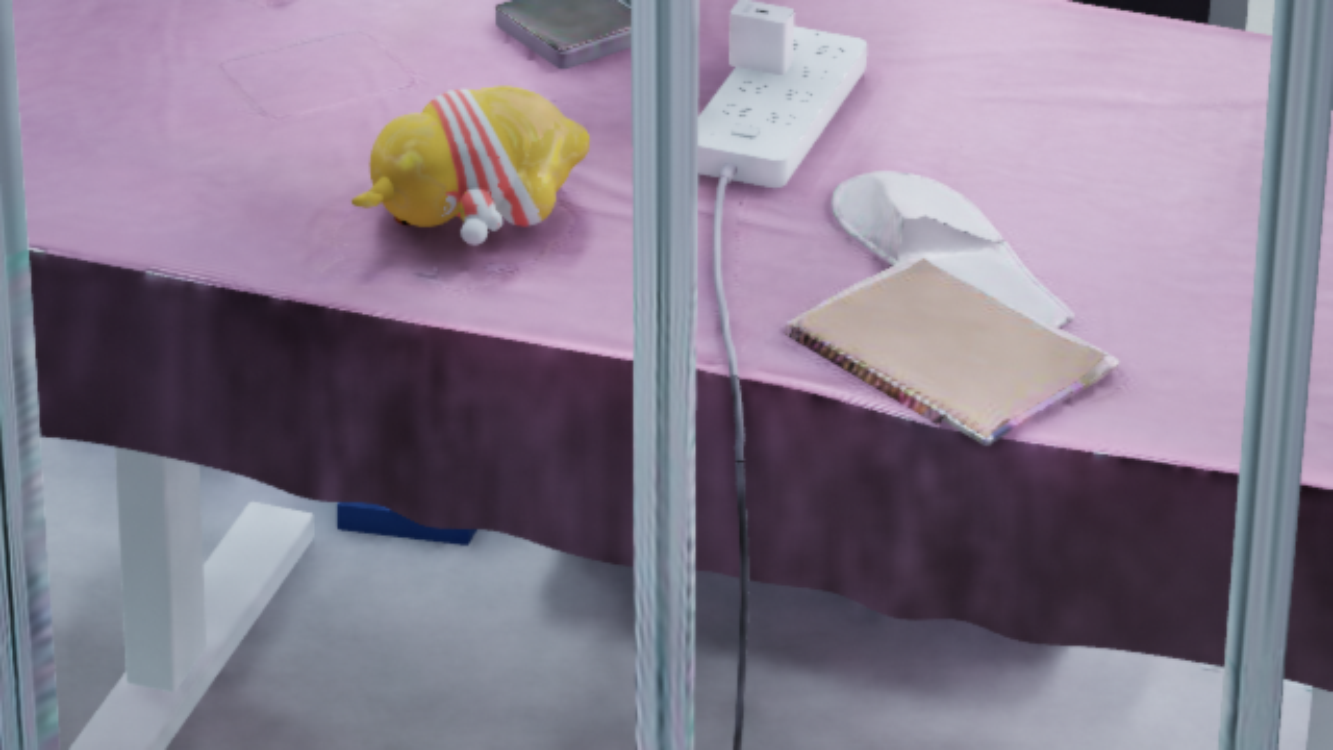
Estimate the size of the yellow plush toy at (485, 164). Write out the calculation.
True size: about 14.6 cm
Edges: (385, 126), (555, 192)
Apparent size = sqrt((555 - 385)^2 + (192 - 126)^2) = 182 px
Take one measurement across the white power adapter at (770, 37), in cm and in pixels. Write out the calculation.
True size: about 5.5 cm
Edges: (728, 37), (793, 37)
Apparent size = 793 - 728 = 65 px
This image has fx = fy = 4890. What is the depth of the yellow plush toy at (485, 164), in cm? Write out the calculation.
Distance from the camera = focal length * true size / apparent size = 4890 * 14.6 / 182 = 392.3 cm
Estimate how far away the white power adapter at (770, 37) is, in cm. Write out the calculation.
Distance from the camera = focal length * true size / apparent size = 4890 * 5.5 / 65 = 413.8 cm
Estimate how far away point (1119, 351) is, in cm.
380.0
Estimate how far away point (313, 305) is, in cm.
383.5
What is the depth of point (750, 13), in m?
4.099
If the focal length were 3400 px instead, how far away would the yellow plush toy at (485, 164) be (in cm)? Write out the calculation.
Distance from the camera = focal length * true size / apparent size = 3400 * 14.6 / 182 = 272.7 cm
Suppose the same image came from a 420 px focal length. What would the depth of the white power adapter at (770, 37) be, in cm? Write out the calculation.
Distance from the camera = focal length * true size / apparent size = 420 * 5.5 / 65 = 35.5 cm
